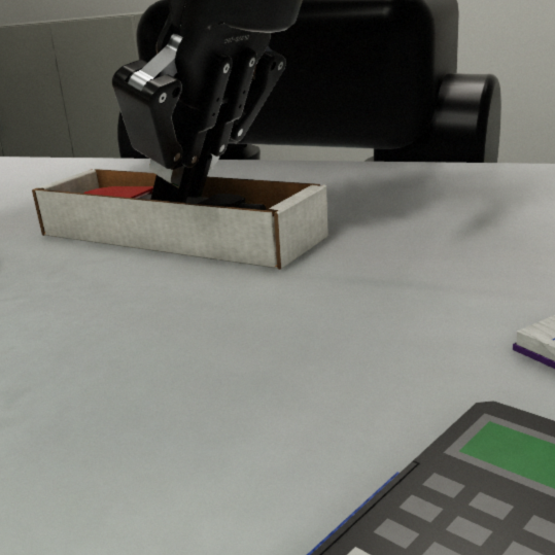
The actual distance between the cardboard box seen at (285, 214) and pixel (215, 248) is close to 1.9 in.
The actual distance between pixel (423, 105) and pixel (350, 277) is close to 10.0 in.
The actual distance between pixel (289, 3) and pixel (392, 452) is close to 9.0 in.
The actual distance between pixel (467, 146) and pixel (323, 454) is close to 16.0 in.
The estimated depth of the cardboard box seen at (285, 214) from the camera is 15.1 in.
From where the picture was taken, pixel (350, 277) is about 14.6 in away.
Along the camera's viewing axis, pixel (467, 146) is 22.9 in out.
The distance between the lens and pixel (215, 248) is 16.0 in.
